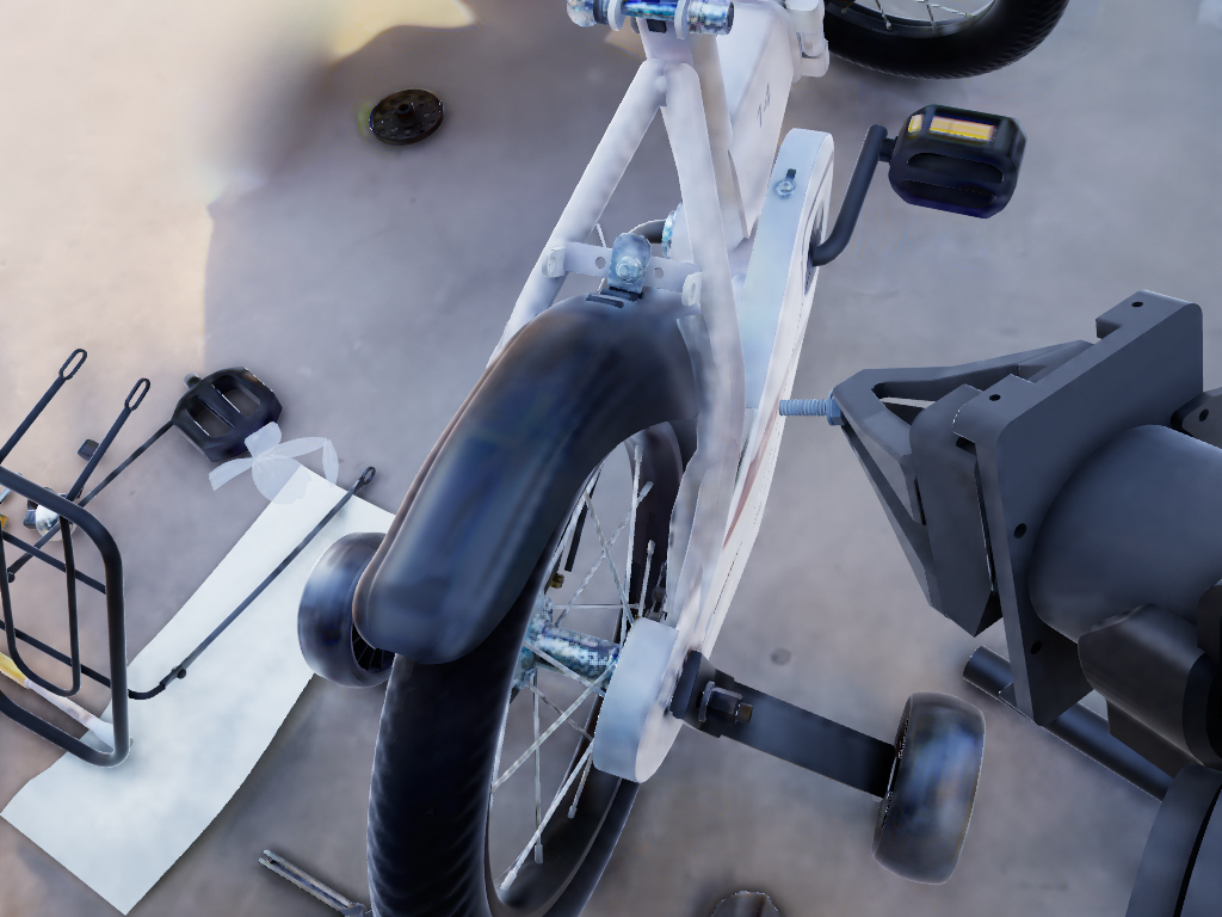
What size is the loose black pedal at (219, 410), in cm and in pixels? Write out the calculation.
Real size: about 7.5 cm
Edges: (188, 441), (254, 376)
Size in pixels = sqrt((254 - 188)^2 + (441 - 376)^2) = 93 px
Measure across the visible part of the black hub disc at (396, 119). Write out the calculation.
Real size: about 7.5 cm
Edges: (371, 128), (442, 104)
Size in pixels = sqrt((442 - 371)^2 + (128 - 104)^2) = 75 px
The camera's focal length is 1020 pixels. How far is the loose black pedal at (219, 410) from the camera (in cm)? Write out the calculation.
Depth = focal length * real size / size in pixels = 1020 * 7.5 / 93 = 82.3 cm
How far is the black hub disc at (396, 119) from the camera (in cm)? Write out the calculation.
Depth = focal length * real size / size in pixels = 1020 * 7.5 / 75 = 102.0 cm
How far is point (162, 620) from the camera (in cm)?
76.9
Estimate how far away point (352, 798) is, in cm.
68.3
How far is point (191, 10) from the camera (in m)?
1.16
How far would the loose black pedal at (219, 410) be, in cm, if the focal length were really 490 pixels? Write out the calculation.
Depth = focal length * real size / size in pixels = 490 * 7.5 / 93 = 39.5 cm
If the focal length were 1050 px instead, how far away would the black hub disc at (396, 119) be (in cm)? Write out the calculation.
Depth = focal length * real size / size in pixels = 1050 * 7.5 / 75 = 105.0 cm
